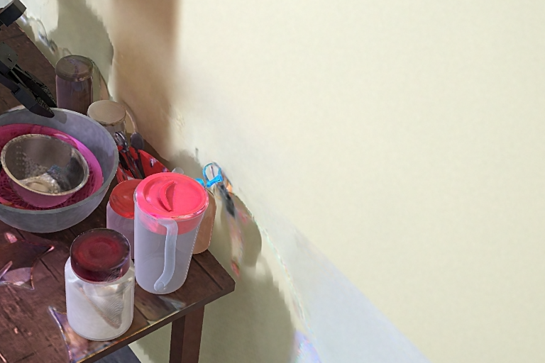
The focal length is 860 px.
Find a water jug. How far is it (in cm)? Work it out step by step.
Position in the image: (157, 250)
Edge pixels: (134, 235), (192, 252)
Span in the image = sqrt((192 - 134)**2 + (252 - 235)**2) = 60 px
Real span ~ 11.9 cm
Depth = focal length * real span / span in the image = 860 * 11.9 / 60 = 170.6 cm
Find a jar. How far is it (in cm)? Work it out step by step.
Position in the image: (88, 309)
Edge pixels: (66, 298), (134, 300)
Span in the image = sqrt((134 - 66)**2 + (300 - 298)**2) = 68 px
Real span ~ 12.3 cm
Depth = focal length * real span / span in the image = 860 * 12.3 / 68 = 155.6 cm
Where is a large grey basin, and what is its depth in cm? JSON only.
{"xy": [79, 125], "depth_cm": 185.5}
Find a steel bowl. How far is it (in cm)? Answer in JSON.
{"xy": [43, 171], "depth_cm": 186.5}
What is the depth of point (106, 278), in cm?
151.4
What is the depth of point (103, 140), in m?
1.831
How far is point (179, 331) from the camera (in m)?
1.917
